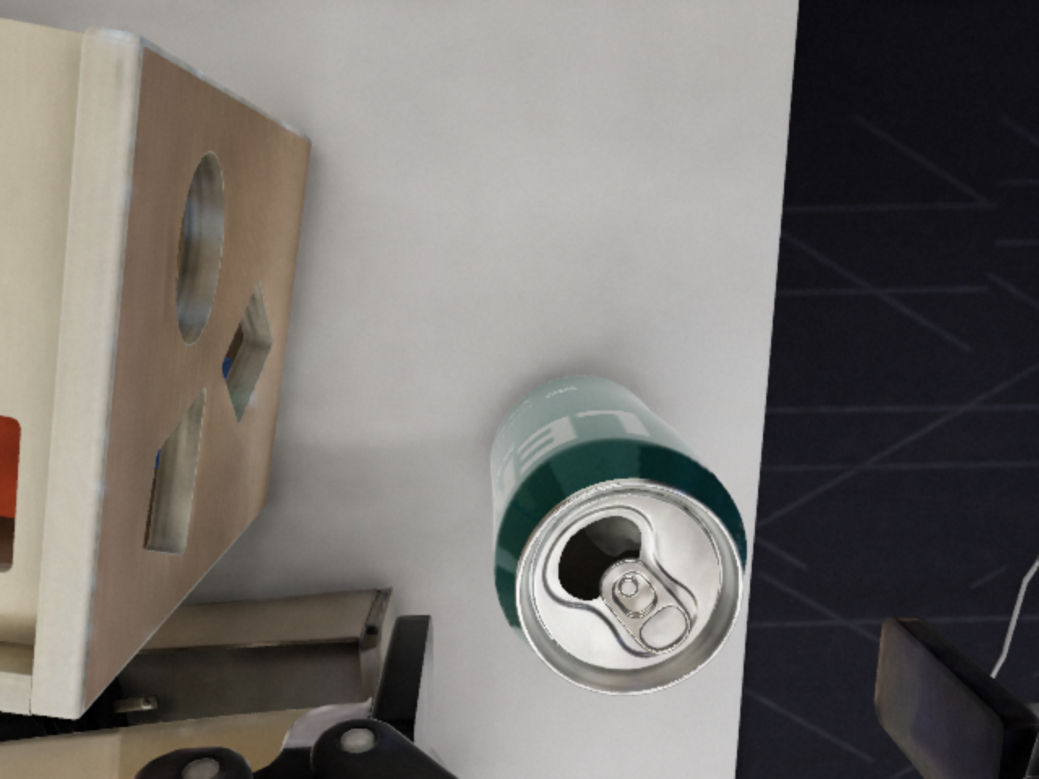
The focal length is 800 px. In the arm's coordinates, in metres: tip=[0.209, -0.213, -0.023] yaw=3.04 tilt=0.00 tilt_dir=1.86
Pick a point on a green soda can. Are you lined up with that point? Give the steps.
Green soda can: pixel (603, 523)
Spot straight below the gripper: (625, 578)
Offset right in the image ≈ -0.004 m
Offset up in the image ≈ 0.010 m
Image right, in the arm's axes = (cos(yaw), sin(yaw)) = (cos(3.04), sin(3.04)) = (-0.995, 0.101)
Image up, in the arm's axes = (-sin(yaw), cos(yaw)) = (-0.101, -0.995)
Move = offset right × image right + offset up × image up = -0.004 × (-0.995, 0.101) + 0.010 × (-0.101, -0.995) = (0.003, -0.010) m
New position = tip + move = (0.209, -0.213) + (0.003, -0.010) = (0.212, -0.223) m
Length of the move = √(0.003² + (-0.010)²) = 0.010 m
Lined up (within 0.02 m)? 0.010 < 0.02, so yes
